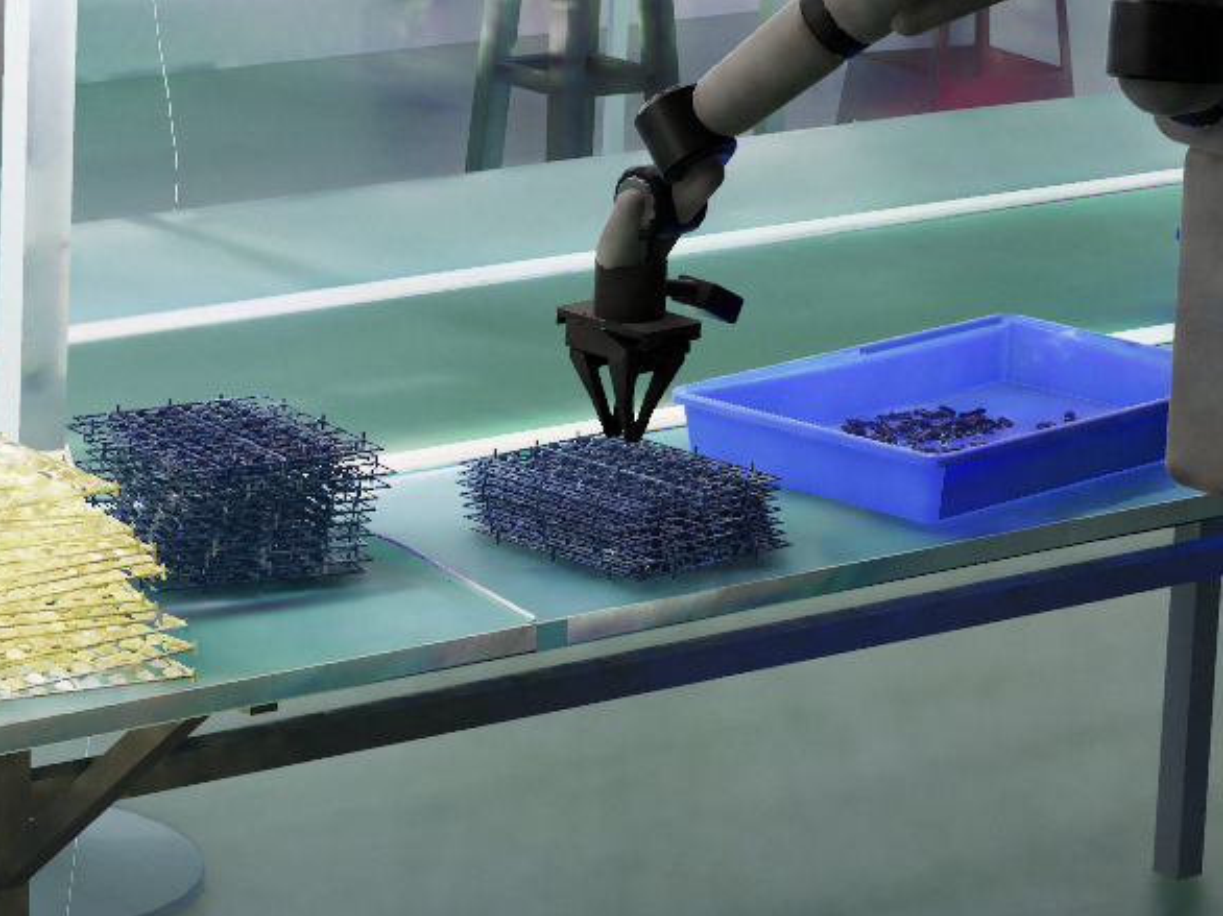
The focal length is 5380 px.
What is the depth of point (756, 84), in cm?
404.7
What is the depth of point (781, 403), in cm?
457.3
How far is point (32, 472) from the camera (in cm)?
390.7
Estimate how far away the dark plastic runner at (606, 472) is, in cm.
432.7
